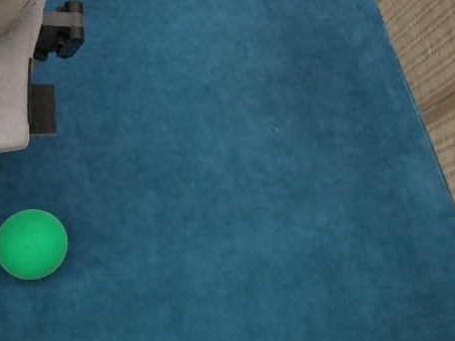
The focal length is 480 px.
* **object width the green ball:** 6.1 cm
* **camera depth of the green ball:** 41.3 cm
